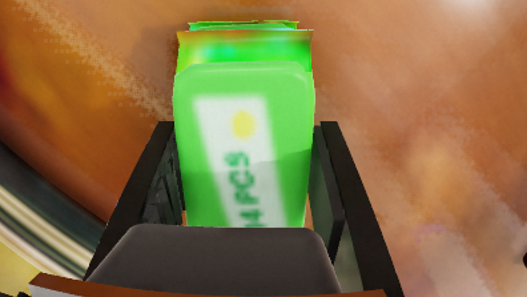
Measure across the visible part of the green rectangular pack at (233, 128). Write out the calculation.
Real size ≈ 4.4 cm
Edges: (174, 128), (312, 128)
Apparent size = 312 - 174 = 138 px
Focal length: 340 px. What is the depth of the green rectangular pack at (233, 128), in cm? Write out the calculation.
Distance = focal length × real size / apparent size = 340 × 4.4 / 138 = 10.8 cm
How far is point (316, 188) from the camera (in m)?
0.108
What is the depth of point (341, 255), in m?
0.082
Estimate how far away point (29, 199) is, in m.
0.156
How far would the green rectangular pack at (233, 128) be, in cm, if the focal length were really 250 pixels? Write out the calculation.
Distance = focal length × real size / apparent size = 250 × 4.4 / 138 = 8.0 cm
